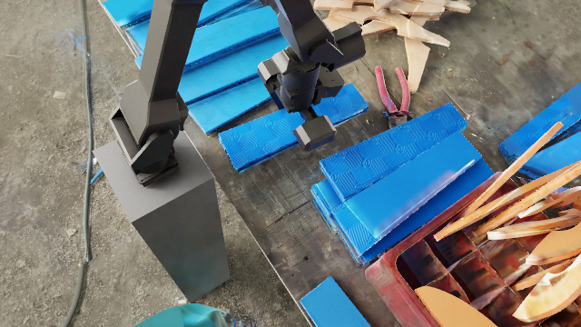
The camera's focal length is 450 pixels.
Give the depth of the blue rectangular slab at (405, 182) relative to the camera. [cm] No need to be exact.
around 75 cm
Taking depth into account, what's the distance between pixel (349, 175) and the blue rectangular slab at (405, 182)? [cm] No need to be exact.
around 9 cm
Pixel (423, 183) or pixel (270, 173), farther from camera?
pixel (270, 173)
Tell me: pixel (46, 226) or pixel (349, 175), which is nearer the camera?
pixel (349, 175)
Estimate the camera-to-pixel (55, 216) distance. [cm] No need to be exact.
around 145 cm
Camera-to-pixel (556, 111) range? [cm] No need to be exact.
around 96 cm
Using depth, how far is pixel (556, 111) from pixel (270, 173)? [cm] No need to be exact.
around 63 cm
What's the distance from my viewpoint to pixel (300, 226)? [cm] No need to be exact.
around 82 cm
